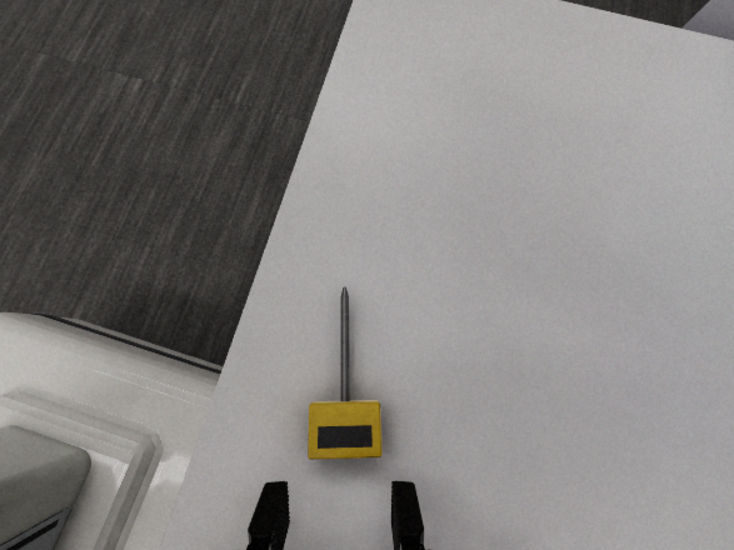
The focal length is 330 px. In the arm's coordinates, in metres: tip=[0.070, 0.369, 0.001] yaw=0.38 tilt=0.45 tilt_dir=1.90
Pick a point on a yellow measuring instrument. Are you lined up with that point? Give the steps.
Yellow measuring instrument: at (351, 428)
Spot straight below the gripper: (342, 479)
Offset right in the image ≈ 0.004 m
Offset up in the image ≈ 0.024 m
Image right, in the arm's axes = (cos(yaw), sin(yaw)) = (cos(0.38), sin(0.38)) = (0.929, 0.371)
Image up, in the arm's axes = (-sin(yaw), cos(yaw)) = (-0.371, 0.929)
Move = offset right * image right + offset up * image up = 0.004 * (0.929, 0.371) + 0.024 * (-0.371, 0.929) = (-0.005, 0.024) m
Goal = tip + move = (0.070, 0.369) + (-0.005, 0.024) = (0.065, 0.393) m
Length of the move = sqrt((-0.005)^2 + 0.024^2) = 0.025 m
Lined up (within 0.02 m)? 0.025 >= 0.02, so no
